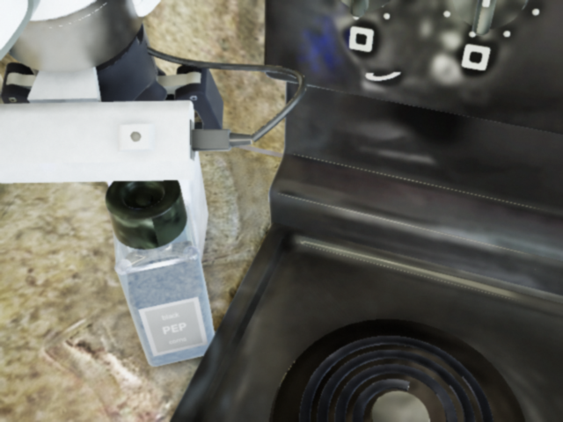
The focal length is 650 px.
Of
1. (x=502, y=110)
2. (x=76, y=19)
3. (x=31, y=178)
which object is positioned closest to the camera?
(x=76, y=19)

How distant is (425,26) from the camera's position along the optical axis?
43.2 cm

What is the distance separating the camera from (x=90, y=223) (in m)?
0.650

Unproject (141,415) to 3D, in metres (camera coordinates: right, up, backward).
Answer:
(-0.109, -0.159, -0.506)

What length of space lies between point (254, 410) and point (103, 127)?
0.818 feet

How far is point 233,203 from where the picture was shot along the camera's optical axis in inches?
26.12

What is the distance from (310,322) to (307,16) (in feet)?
0.799

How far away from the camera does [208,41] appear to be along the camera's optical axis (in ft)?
2.110

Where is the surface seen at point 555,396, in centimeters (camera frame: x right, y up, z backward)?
(20.5, -13.9, -48.6)

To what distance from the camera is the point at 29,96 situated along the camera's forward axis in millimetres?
363

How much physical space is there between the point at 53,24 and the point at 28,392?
1.060ft

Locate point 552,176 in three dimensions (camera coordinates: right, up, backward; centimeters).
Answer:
(21.6, 2.8, -51.6)

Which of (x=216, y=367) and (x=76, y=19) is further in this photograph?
(x=216, y=367)

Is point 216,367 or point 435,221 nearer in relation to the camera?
point 216,367

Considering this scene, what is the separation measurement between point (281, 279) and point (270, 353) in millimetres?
75

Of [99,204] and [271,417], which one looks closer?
[271,417]

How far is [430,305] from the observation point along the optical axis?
547mm

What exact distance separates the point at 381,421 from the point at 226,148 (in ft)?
0.755

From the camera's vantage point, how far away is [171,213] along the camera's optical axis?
42.5 centimetres

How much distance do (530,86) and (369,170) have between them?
17.5cm

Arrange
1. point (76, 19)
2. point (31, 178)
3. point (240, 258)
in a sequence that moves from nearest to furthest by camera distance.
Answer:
point (76, 19) → point (31, 178) → point (240, 258)

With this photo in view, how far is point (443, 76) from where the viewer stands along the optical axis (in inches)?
17.60

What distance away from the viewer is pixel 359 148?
56.6cm
